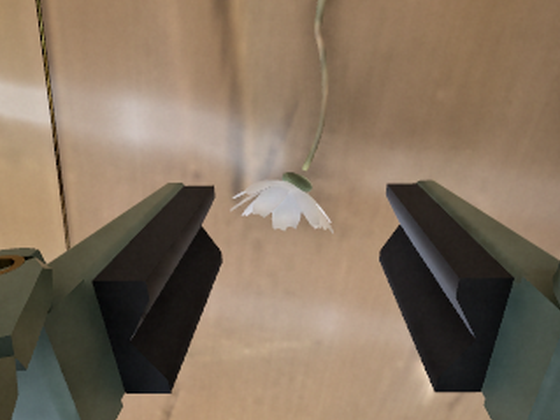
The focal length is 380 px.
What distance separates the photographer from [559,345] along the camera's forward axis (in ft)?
0.13

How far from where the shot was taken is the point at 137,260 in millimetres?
59

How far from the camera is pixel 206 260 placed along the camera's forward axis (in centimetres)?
9.4

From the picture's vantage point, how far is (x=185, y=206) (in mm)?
84

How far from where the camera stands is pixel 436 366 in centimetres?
5.8

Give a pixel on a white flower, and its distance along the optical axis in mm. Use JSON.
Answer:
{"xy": [290, 190], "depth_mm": 166}

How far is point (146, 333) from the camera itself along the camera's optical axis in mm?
61

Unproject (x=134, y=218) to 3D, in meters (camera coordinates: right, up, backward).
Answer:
(-0.027, -0.003, -0.075)

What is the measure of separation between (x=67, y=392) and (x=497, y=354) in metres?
0.06

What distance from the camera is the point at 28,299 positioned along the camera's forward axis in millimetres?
38

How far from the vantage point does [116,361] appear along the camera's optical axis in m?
0.06

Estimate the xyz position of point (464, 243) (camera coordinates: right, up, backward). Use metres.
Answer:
(0.030, -0.007, -0.062)

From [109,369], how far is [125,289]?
0.045 ft
